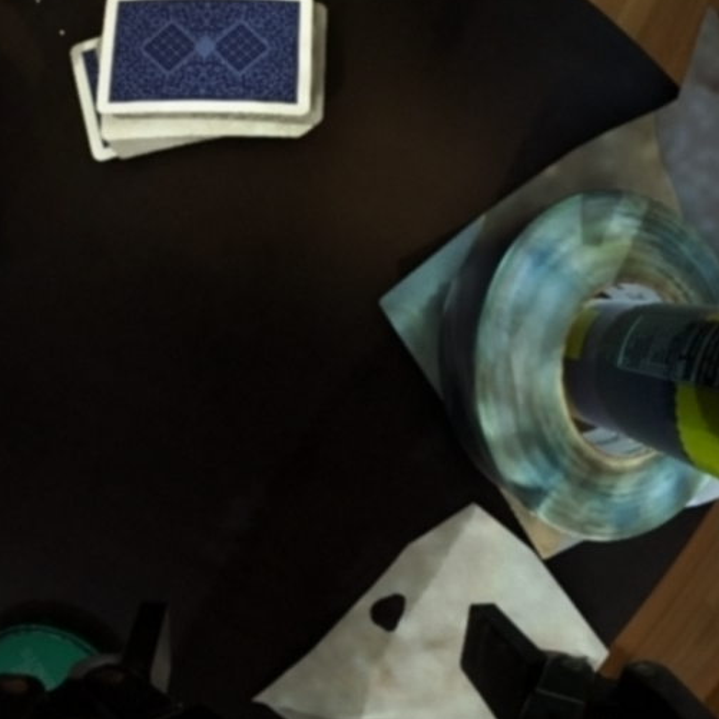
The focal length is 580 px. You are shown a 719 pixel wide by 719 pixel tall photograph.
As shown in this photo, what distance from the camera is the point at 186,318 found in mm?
247

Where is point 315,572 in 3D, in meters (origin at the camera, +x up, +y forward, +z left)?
(-0.104, 0.268, 0.020)

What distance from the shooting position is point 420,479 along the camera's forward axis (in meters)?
0.274

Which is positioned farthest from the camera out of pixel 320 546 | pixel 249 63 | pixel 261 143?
pixel 320 546

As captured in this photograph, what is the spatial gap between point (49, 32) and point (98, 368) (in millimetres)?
172

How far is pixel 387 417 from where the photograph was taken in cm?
26.8

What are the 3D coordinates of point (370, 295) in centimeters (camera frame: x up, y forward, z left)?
(2.9, 26.2, -0.5)

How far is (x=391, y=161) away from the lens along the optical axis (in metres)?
0.259

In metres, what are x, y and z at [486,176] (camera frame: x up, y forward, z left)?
(0.089, 0.268, -0.063)

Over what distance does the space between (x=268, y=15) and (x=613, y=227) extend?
168 millimetres

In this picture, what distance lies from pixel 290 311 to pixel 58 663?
0.218 metres

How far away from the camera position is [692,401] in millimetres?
162

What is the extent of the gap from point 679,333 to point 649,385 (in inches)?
0.84

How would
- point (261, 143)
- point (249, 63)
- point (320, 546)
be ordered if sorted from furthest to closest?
point (320, 546) > point (261, 143) > point (249, 63)

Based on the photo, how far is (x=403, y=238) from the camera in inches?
10.33

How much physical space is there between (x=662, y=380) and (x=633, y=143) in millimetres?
155

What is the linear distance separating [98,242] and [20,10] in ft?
0.445

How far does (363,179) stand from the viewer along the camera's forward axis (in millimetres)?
257

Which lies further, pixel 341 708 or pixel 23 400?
pixel 341 708

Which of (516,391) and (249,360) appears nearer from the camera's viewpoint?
(516,391)

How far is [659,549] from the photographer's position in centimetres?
30.8

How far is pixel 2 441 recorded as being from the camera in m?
0.233
